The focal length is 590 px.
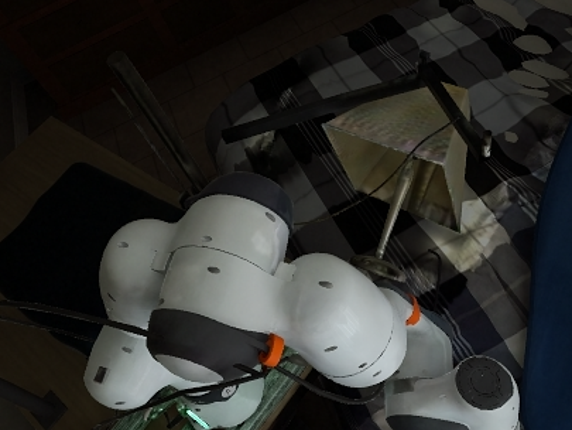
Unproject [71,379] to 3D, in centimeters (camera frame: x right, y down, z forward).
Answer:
(-47.2, 36.2, 130.7)

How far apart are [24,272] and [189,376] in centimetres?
90.5

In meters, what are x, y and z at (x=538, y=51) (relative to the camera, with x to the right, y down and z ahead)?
(0.701, -0.452, 1.606)

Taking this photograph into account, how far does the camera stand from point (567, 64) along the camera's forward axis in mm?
1542

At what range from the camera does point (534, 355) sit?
1.085 meters

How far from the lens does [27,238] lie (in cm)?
136.7

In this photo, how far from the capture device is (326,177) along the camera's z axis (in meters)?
1.513

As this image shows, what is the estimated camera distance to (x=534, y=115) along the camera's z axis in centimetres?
147.4

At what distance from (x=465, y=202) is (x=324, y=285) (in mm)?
902

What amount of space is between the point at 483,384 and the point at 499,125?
94.0 centimetres

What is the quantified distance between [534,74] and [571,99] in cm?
13.5

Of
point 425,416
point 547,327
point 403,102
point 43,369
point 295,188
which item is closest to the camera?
point 425,416

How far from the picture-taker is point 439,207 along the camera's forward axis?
4.284ft

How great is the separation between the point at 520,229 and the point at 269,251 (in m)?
0.917

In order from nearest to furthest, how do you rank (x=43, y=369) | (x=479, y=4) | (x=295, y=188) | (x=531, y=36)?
(x=43, y=369), (x=295, y=188), (x=531, y=36), (x=479, y=4)

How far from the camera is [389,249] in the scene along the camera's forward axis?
134.2 cm

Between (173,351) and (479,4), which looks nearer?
(173,351)

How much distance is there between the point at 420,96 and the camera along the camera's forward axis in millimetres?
1203

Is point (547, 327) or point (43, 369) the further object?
point (43, 369)

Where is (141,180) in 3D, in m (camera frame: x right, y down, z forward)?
(-0.389, -0.094, 1.593)

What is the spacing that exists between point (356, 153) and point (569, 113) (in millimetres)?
581

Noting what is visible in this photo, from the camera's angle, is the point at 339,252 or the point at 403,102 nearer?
the point at 403,102

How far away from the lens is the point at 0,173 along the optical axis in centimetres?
178.3
